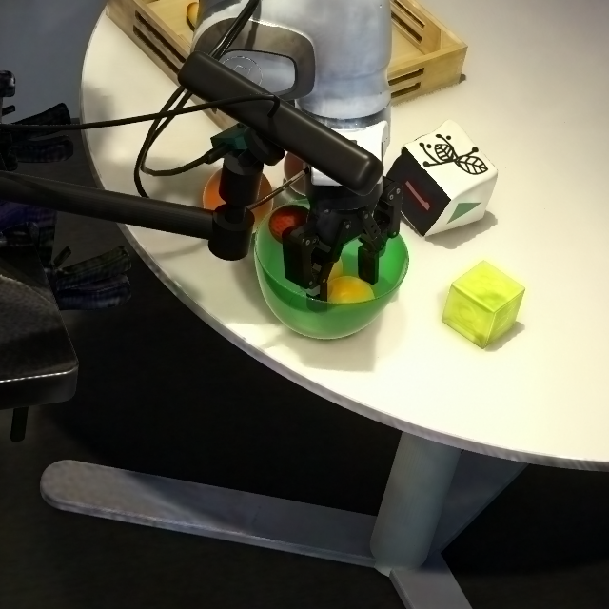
The distance from the camera to the light green cube at [493, 304] comes out to 2.0 meters.
As for the spot at [310, 397] and the spot at [421, 206], the farther away is the spot at [310, 397].
The spot at [571, 104] lies at roughly 2.4 meters from the camera.
Between the spot at [102, 146] and the spot at [9, 514], the one lying at greater depth is the spot at [9, 514].
Looking through the camera, the spot at [245, 604] is about 2.7 meters away.
Measured in 3D, the distance from the light green cube at [493, 304] to the spot at [571, 104] is 0.4 meters.
Along the camera's viewing axis, the spot at [547, 537] is 2.9 meters out.
The real-world distance between the spot at [245, 604] and the spot at [102, 146] is approximately 0.8 meters.
